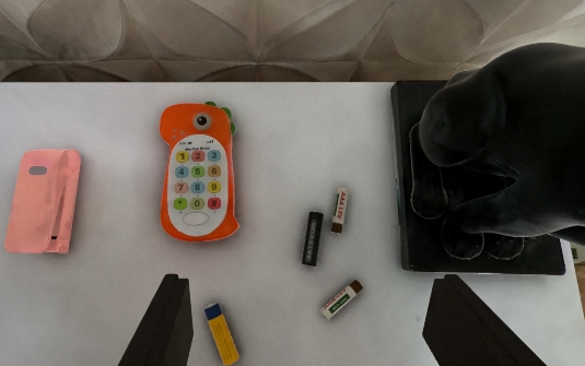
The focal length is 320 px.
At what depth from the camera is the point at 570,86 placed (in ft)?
0.602

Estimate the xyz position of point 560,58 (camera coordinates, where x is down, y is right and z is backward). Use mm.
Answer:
(-77, 156, -212)

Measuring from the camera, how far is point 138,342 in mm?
72

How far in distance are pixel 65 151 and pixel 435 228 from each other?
34.5 centimetres

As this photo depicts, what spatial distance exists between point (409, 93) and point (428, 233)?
0.137 m

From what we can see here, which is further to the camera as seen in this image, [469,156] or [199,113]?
[199,113]

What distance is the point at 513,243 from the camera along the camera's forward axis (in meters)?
0.301

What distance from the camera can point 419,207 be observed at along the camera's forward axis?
0.299m

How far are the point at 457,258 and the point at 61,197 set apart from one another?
36.0 cm

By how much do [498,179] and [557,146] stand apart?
0.158 m

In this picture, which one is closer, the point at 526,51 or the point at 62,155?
the point at 526,51

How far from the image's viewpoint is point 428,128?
0.281 m

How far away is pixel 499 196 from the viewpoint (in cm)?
23.9

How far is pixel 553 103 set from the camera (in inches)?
7.36

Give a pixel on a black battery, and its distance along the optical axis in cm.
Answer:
(309, 260), 29.9 cm

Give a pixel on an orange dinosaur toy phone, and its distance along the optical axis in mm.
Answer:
(195, 129), 297 mm

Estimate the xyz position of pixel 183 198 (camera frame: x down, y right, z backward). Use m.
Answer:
(0.011, -0.103, -0.282)

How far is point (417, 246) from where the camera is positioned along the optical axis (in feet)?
1.017
